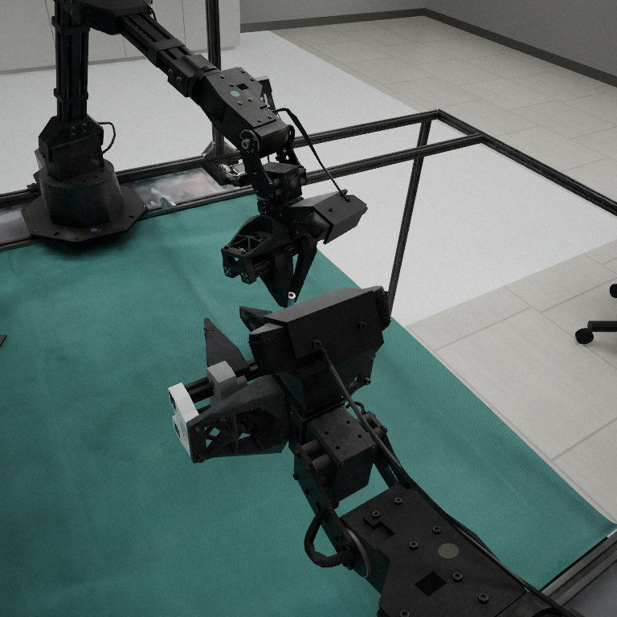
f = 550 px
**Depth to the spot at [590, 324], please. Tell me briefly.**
Maybe 191.5 centimetres.

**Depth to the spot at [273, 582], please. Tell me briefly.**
Maybe 55.4 centimetres.

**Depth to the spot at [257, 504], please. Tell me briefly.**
Maybe 61.8 centimetres.

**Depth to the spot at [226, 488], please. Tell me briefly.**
Maybe 63.1 centimetres.

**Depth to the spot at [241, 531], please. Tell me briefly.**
Maybe 59.3 centimetres.

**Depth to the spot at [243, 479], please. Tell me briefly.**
Maybe 64.1 centimetres.

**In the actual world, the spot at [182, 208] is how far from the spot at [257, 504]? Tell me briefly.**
Around 63.2 centimetres.

